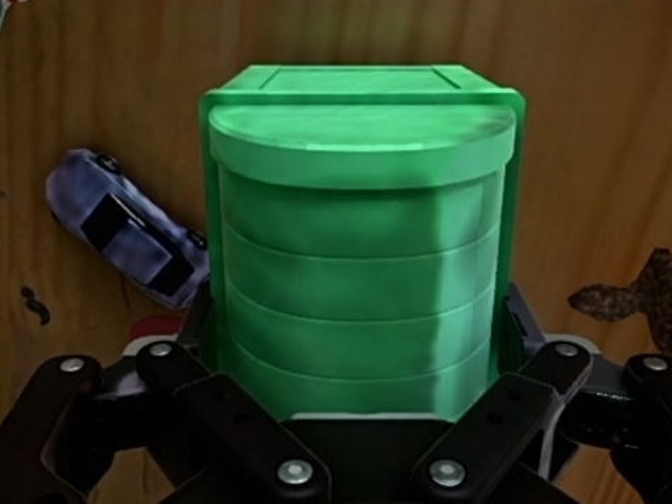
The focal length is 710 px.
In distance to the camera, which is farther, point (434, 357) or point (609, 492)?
point (609, 492)

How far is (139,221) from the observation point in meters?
0.28

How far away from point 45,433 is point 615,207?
241mm

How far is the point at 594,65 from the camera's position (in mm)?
274

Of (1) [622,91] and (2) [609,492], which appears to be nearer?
(1) [622,91]

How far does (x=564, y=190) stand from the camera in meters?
0.29

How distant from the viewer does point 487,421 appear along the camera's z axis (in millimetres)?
130

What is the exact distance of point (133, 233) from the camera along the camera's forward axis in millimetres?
283

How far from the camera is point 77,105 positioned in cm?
28.4

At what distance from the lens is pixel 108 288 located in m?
0.32

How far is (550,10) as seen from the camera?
0.874 feet

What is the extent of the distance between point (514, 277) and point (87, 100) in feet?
0.63

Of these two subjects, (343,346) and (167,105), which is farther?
(167,105)

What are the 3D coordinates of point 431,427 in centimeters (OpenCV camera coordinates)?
(1.9, 3.5, 13.9)

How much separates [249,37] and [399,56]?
5.8 centimetres

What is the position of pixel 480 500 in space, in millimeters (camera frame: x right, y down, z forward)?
(24, 41, 116)

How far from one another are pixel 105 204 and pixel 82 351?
0.271ft
